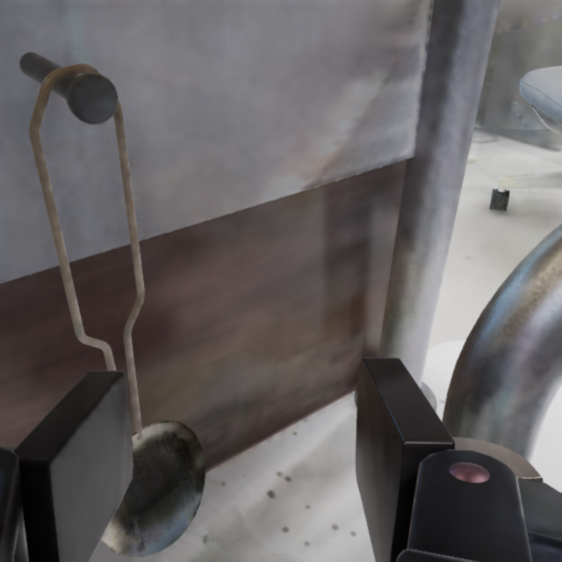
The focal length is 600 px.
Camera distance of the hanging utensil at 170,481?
roughly 19.0 cm

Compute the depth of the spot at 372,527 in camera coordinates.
roughly 9.5 cm

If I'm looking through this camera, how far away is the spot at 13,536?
roughly 6.3 cm

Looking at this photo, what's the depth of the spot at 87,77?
roughly 11.4 cm

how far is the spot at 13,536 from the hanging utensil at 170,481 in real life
roughly 13.3 cm

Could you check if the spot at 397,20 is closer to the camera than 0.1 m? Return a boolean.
false

